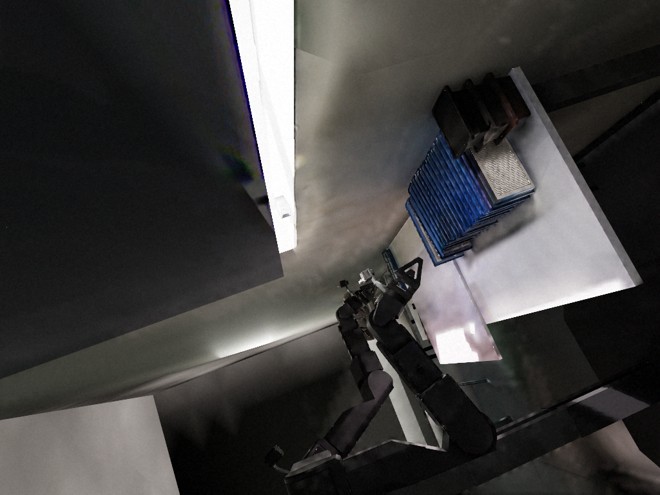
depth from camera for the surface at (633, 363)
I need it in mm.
Looks like 1365 mm.
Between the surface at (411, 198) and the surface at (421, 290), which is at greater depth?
The surface at (421, 290) is further.
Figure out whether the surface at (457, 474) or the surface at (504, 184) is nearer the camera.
Closer: the surface at (504, 184)
